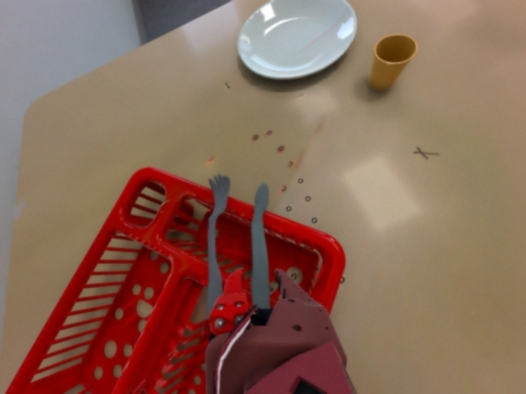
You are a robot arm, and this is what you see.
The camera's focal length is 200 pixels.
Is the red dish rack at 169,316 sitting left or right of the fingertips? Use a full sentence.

To grasp the red dish rack at 169,316, the jaws have to slide left.

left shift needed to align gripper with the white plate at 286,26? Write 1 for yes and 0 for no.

0

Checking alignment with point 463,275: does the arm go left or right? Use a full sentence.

From the hand's current position, point 463,275 is to the right.

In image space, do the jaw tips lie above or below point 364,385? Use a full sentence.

In the 2D image, the jaw tips are above point 364,385.

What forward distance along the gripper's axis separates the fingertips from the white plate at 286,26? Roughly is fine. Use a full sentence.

Along where the gripper points, the separation between its tips and the white plate at 286,26 is 10 in.

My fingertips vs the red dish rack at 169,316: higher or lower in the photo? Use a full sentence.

The fingertips are higher in the photo.

